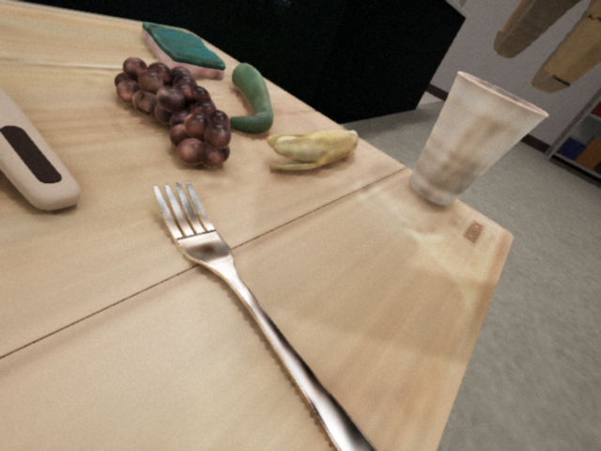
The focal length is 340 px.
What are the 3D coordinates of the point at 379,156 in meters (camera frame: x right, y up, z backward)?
(0.101, 0.088, -0.431)

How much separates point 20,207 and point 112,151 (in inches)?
3.07

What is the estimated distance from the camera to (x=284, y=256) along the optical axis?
0.715ft

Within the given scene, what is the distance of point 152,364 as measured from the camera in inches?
5.45

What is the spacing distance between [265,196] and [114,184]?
103 mm

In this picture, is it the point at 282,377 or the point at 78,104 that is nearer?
the point at 282,377

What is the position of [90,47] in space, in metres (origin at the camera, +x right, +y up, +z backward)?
(-0.229, 0.194, -0.370)

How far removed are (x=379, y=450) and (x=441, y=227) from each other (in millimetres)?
237

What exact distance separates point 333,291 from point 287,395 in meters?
0.074

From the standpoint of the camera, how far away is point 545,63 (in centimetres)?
23.0

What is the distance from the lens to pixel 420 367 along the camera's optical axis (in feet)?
0.614

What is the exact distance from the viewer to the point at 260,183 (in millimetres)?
277

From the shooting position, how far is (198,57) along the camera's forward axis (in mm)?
412

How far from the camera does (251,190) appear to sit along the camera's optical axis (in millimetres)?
265

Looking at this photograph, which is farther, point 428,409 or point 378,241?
point 378,241

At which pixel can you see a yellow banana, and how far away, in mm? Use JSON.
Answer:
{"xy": [334, 147], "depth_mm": 329}

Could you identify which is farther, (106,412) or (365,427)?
(365,427)

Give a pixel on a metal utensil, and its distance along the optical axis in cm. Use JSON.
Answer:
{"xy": [344, 435], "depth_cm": 14.0}

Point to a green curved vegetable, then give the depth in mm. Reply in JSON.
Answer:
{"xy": [247, 80], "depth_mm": 400}

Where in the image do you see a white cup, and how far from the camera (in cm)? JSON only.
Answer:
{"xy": [500, 125], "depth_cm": 30.7}

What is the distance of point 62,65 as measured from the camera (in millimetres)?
314
